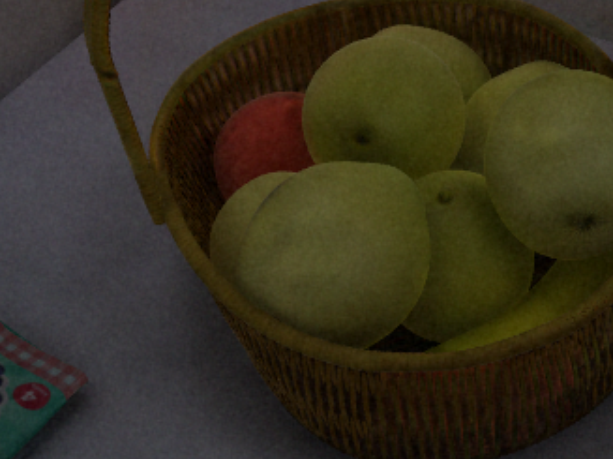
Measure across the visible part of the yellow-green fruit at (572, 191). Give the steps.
Physical size ≈ 7.8 cm
Edge pixels: (572, 69), (572, 260)
Size in the image = 260 - 69 = 191 px
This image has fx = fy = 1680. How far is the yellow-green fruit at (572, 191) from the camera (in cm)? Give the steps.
Distance = focal length × physical size / size in the image = 1680 × 7.8 / 191 = 68.6 cm
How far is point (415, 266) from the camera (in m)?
0.669
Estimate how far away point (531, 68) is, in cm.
77.5
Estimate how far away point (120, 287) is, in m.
0.828
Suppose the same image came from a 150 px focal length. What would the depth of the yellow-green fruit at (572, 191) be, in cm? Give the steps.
Distance = focal length × physical size / size in the image = 150 × 7.8 / 191 = 6.1 cm
